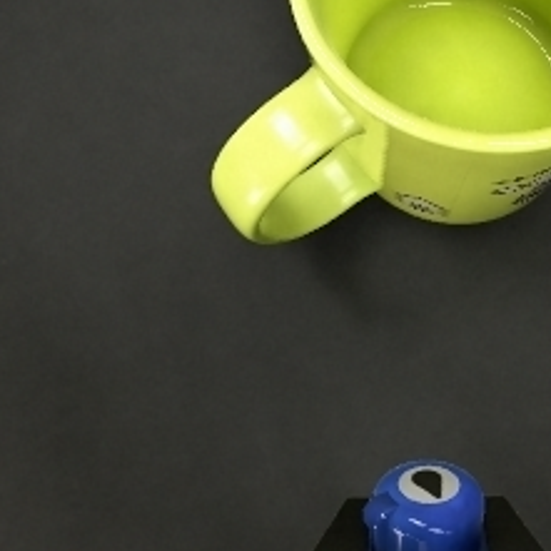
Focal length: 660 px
(1) Can you tell how far the yellow green mug located at 445,61 is from the camera? Use cm.
Solution: 20.2 cm
(2) How far does the surface at 507,165 lie from the point of view of this shot? Use cm.
Solution: 12.5 cm
(3) Give me the direct distance from the yellow green mug located at 445,61 to the surface at 395,282. Use cm.
Solution: 7.5 cm
(4) How much distance lies between the surface at 58,88 and the surface at 507,165, point to point? Use cm.
Solution: 18.2 cm
(5) does the camera sit more than 10 cm from the surface at 537,58
Solution: yes
(6) The surface at 360,275 — depth? Use cm.
Solution: 21.2 cm
(7) For this image, determine the depth of the surface at 58,88. Use cm.
Solution: 24.0 cm
